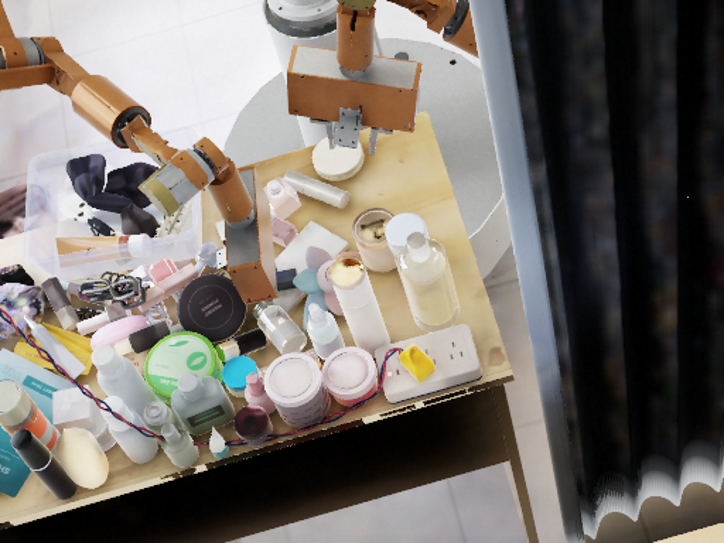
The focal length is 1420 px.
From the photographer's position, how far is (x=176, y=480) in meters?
1.902

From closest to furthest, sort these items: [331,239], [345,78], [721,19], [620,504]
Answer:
[721,19] < [345,78] < [331,239] < [620,504]

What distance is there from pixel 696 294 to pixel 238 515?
0.713 metres

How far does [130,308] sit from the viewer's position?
1913mm

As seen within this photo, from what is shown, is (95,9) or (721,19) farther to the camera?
(95,9)

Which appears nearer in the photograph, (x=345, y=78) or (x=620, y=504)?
(x=345, y=78)

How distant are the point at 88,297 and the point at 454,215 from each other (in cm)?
52.1

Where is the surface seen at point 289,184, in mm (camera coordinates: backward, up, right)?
(-2022, 124, -104)

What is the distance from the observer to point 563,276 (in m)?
1.731

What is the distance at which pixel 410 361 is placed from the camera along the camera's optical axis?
5.856 ft

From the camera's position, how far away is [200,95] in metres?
3.128

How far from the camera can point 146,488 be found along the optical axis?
6.243 ft

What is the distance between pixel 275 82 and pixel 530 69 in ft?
4.334

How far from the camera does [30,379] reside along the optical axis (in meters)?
1.920

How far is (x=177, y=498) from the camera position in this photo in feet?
6.384

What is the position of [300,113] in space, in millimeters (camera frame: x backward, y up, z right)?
(-1734, 193, -75)

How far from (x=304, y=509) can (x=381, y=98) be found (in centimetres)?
67.8
